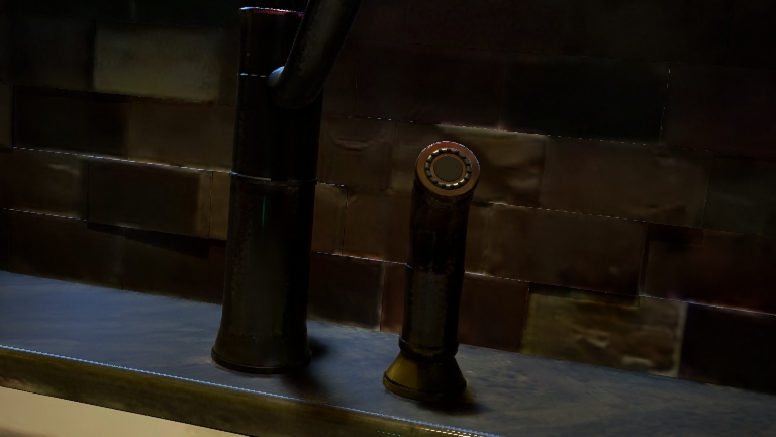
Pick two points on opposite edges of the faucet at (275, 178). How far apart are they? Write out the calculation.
Real span ≈ 19.9 cm
Opposite edges: (259, 374), (289, 11)
Span in pixels = √((289 − 259)² + (374 − 11)²) = 364 px
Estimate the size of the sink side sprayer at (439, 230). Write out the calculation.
Real span ≈ 12.1 cm
Opposite edges: (423, 361), (451, 141)
Span in pixels = √((451 − 423)² + (361 − 141)²) = 222 px
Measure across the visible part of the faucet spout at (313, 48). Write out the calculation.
Real span ≈ 2.2 cm
Opposite edges: (294, 39), (336, 61)
Span in pixels = √((336 − 294)² + (61 − 39)²) = 47 px
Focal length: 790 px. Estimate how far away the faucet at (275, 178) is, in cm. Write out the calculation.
Depth = focal length × real span / span in pixels = 790 × 19.9 / 364 = 43.2 cm
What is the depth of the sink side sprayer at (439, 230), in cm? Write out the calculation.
Depth = focal length × real span / span in pixels = 790 × 12.1 / 222 = 43.1 cm
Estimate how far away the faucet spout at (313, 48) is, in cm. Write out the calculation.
Depth = focal length × real span / span in pixels = 790 × 2.2 / 47 = 37.0 cm
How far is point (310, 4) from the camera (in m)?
0.34
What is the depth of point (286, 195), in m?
0.43
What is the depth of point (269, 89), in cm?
41.5
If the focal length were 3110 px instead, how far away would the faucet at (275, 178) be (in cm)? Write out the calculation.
Depth = focal length × real span / span in pixels = 3110 × 19.9 / 364 = 170.0 cm
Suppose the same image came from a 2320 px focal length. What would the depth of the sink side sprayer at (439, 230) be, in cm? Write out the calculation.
Depth = focal length × real span / span in pixels = 2320 × 12.1 / 222 = 126.5 cm
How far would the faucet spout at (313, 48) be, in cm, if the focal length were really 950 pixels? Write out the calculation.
Depth = focal length × real span / span in pixels = 950 × 2.2 / 47 = 44.5 cm
